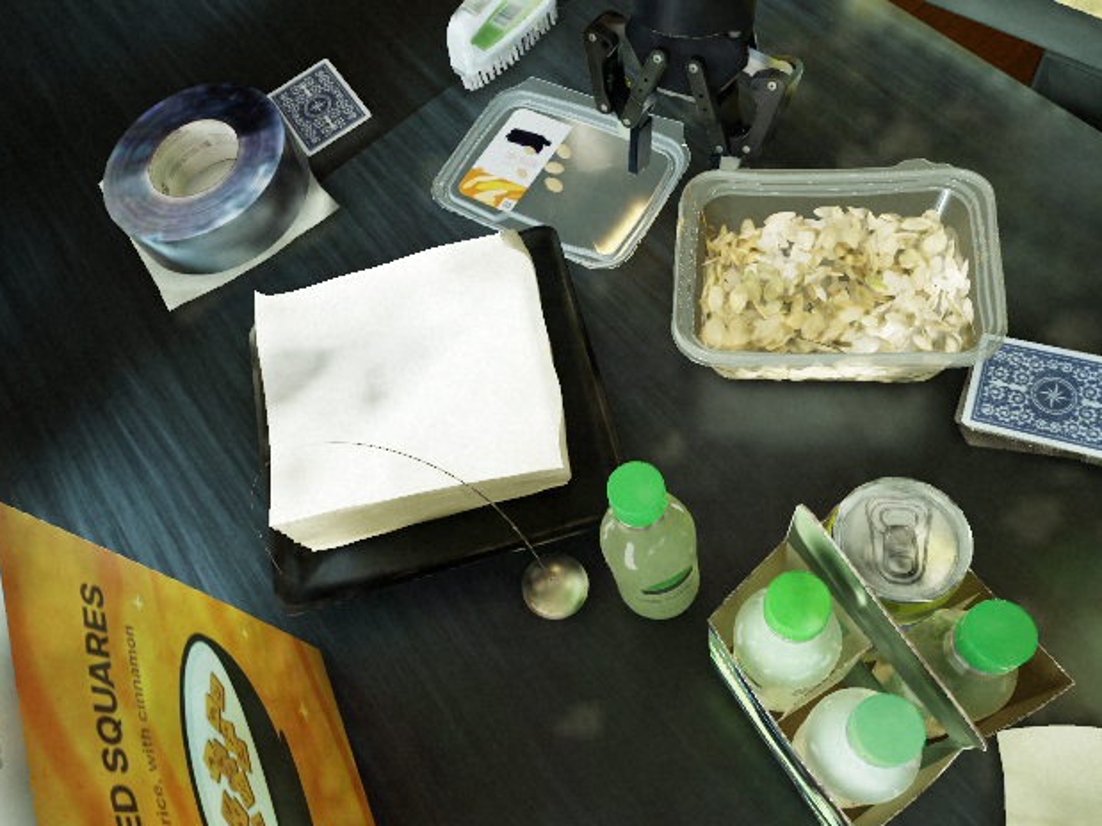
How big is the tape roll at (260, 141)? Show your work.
Actual size: about 14.9 cm
Opposite edges: (140, 247), (277, 110)
Size in the image = sqrt((277 - 140)^2 + (247 - 110)^2) = 194 px
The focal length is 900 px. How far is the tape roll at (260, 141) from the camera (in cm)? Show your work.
Depth = focal length * actual size / size in the image = 900 * 14.9 / 194 = 69.1 cm
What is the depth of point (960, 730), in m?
0.347
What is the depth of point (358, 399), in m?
0.534
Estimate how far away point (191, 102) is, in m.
0.726
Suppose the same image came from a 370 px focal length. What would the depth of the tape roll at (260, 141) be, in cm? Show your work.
Depth = focal length * actual size / size in the image = 370 * 14.9 / 194 = 28.4 cm
